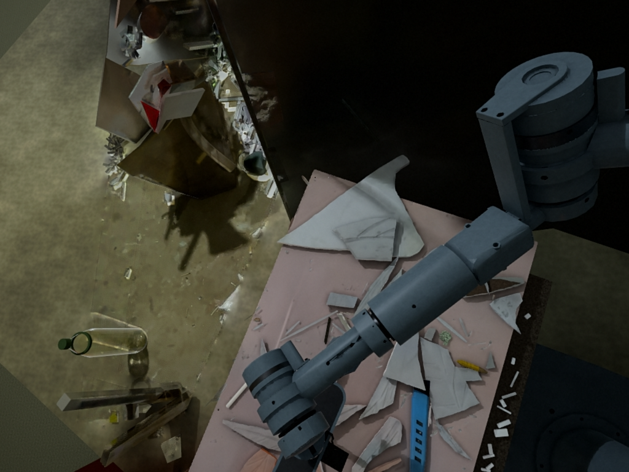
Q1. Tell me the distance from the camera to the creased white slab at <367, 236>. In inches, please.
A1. 28.5 in.

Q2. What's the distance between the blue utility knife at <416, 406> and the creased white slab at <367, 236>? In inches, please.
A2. 12.8 in.

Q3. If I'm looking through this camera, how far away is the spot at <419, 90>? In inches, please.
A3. 30.1 in.

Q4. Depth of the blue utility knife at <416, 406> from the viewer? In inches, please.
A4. 25.6 in.

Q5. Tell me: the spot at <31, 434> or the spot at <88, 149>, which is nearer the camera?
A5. The spot at <31, 434>.

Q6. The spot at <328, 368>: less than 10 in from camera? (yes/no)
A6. No.

